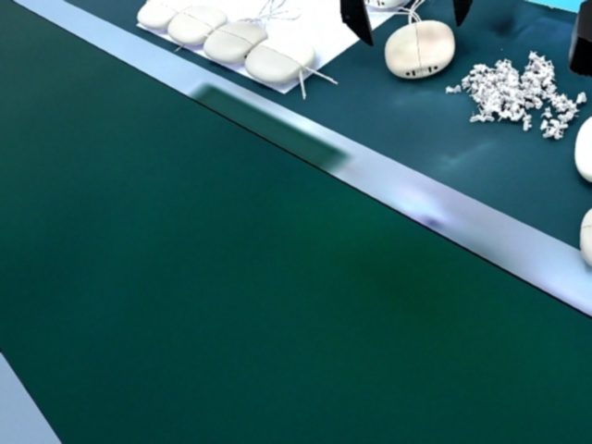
Input: the depth at the spot at pixel (135, 179), in inches? Tell me briefly.
Output: About 36.5 in from the camera.
Input: Camera-to-spot at pixel (286, 358) range, in inches? Tell me briefly.
Output: Roughly 26.2 in.
Input: Quick one: depth of the spot at pixel (214, 134), in inches? Tell me briefly.
Output: Roughly 37.0 in.
Input: Is distance camera to the spot at pixel (477, 419) smaller than 40 in? Yes or no?
Output: yes
